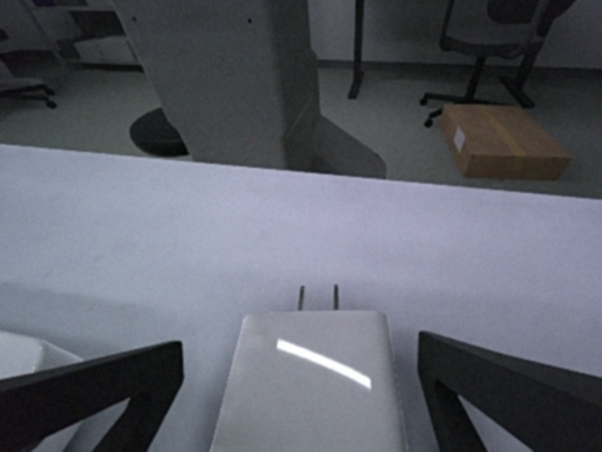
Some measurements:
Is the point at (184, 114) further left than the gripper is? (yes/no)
Yes
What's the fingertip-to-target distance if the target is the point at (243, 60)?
~32.3 cm
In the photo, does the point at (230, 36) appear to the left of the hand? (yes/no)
Yes
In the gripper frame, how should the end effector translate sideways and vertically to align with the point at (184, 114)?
Left 20.2 cm / up 16.1 cm
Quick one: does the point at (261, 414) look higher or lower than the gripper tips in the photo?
Lower
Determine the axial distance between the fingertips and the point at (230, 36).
~21.8 cm
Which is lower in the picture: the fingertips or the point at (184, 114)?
The fingertips
